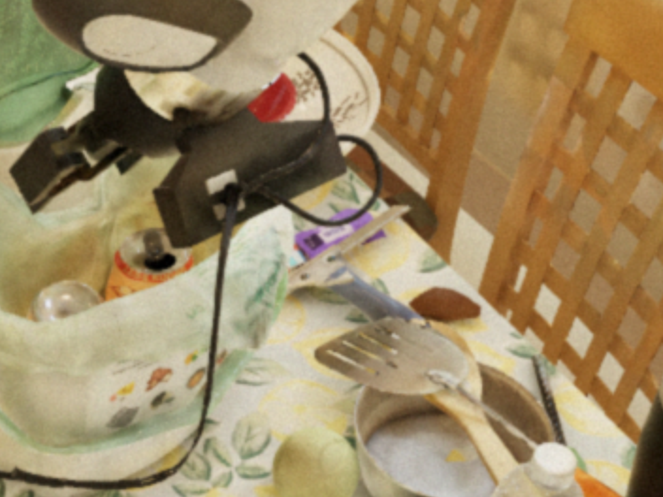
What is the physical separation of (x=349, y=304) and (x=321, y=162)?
427 mm

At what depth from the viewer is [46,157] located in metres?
0.86

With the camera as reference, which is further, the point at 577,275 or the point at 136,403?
the point at 577,275

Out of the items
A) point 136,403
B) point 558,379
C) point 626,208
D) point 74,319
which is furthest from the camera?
point 626,208

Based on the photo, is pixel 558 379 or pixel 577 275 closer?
pixel 558 379

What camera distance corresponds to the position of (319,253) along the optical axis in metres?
1.33

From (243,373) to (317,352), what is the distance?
84 millimetres

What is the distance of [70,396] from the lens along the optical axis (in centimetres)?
98.1

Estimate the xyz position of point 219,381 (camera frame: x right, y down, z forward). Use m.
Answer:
(-0.085, 0.100, 1.061)

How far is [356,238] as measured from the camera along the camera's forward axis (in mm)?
1334

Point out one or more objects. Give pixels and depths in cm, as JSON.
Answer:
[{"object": "slotted metal spatula", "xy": [422, 354], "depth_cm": 116.3}]

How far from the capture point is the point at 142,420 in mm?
1033

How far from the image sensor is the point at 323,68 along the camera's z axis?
1517 millimetres

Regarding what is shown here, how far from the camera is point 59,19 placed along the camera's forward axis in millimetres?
697

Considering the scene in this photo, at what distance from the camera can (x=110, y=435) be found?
39.90 inches

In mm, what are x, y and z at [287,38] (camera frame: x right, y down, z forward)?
(-24, -111, 748)

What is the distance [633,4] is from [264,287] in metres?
0.59

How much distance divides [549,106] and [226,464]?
0.59 meters
